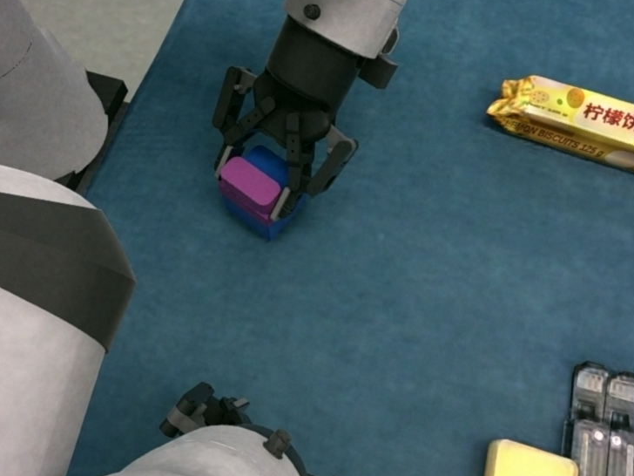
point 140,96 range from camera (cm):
61.4
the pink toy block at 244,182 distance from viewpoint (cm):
48.6
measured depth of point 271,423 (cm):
48.3
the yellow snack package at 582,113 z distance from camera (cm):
56.3
